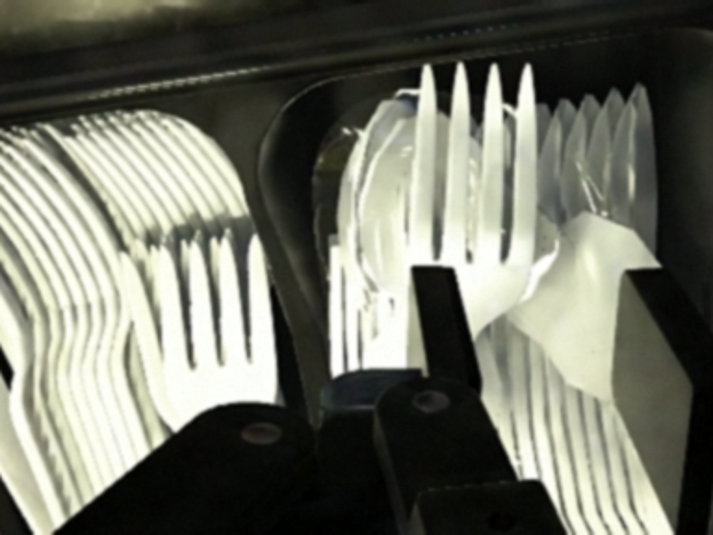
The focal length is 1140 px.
Question: From the white fork located at x=485, y=287, how far is point x=104, y=298? Give it in millimeters. Just the number.
Answer: 94

Question: In this picture, how far from the camera is point x=478, y=288? Give it in millimeters. Just the number.
Answer: 240

Question: Tell me the distance from the viewpoint to the white fork located at x=485, y=287. Give it in millimeters. Just the number.
Answer: 240

Question: Say how far point x=478, y=288 is from point x=188, y=515. Give it in millimeters. Just the number.
Answer: 143

